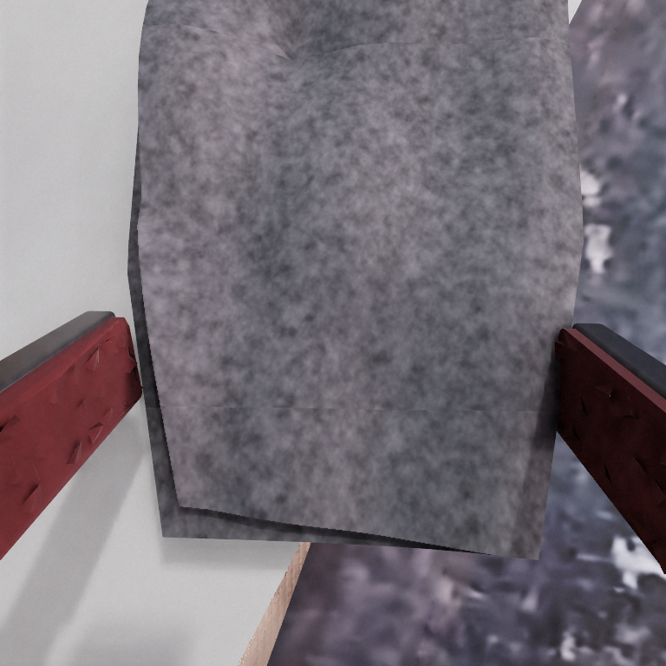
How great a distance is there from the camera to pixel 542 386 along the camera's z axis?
6.6 cm

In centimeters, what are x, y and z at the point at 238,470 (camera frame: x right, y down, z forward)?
(-1.6, 2.3, 6.7)

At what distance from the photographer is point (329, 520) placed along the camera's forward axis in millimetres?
64

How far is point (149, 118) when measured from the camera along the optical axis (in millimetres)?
77

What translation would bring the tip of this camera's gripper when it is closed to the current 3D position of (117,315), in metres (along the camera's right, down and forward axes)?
(-0.059, -0.010, 0.033)

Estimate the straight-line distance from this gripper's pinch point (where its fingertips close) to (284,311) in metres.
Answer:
0.01

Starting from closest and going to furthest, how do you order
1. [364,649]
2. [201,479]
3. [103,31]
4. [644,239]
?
[201,479] < [103,31] < [364,649] < [644,239]

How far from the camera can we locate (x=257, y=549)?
0.10m

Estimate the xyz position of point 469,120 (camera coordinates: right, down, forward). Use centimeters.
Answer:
(2.8, -4.3, 8.0)

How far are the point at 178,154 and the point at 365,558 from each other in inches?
6.57

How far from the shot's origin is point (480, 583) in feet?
0.55

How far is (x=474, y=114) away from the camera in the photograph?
8.0 centimetres

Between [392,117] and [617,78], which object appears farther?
[617,78]

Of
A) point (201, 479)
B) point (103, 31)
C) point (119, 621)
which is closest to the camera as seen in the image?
point (201, 479)

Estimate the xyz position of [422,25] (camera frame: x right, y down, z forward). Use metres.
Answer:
(0.019, -0.065, 0.084)

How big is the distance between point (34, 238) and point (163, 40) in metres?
0.07

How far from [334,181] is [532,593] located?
0.18 meters

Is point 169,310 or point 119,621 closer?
point 169,310

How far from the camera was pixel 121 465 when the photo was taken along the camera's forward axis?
0.325ft

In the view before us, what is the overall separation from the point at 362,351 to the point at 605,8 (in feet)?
0.89

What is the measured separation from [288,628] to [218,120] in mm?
188

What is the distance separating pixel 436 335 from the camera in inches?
2.76

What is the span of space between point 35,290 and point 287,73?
87mm

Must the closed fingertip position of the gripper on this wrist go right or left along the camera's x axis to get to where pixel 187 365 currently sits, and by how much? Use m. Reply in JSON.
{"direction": "left", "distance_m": 0.027}

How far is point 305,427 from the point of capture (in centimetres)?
6.7

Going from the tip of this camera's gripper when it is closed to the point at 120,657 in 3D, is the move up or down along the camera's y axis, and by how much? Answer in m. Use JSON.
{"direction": "down", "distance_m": 0.070}

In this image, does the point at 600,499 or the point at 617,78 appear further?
the point at 617,78
